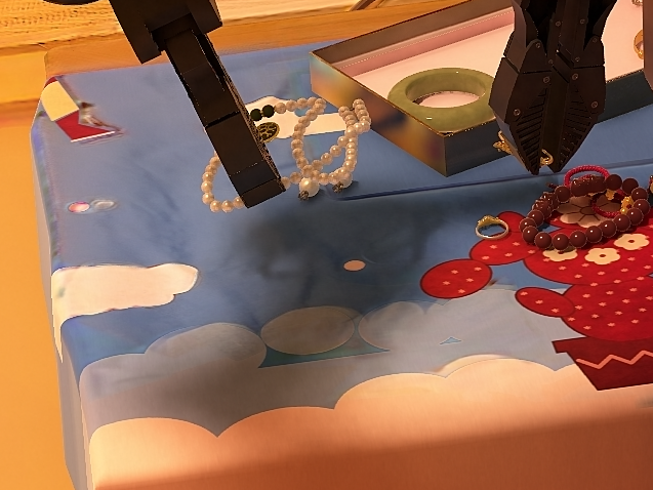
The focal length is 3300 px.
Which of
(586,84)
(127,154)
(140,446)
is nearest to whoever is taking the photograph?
(140,446)

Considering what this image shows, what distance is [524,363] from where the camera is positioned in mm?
1997

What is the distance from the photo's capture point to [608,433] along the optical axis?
6.406 feet

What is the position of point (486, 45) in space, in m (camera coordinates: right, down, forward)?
(0.116, -0.145, 2.392)

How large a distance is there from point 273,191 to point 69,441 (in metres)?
0.22

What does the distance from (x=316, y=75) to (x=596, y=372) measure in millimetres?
439

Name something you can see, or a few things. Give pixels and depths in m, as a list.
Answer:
- dark red bead bracelet (536, 220): 2.140 m
- white pearl necklace (303, 165): 2.068 m

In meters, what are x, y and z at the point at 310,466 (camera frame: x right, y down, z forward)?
(-0.010, 0.130, 1.935)

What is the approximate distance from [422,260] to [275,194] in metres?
0.12

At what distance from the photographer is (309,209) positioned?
2.19m

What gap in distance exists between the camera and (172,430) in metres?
1.96

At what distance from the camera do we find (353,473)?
1.94 metres

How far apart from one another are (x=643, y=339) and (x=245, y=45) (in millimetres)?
527

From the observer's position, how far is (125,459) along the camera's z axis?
6.342ft

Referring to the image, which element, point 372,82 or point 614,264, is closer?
point 614,264

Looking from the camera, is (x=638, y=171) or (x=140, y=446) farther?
(x=638, y=171)

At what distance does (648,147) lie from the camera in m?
2.24

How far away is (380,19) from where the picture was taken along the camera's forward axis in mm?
2449
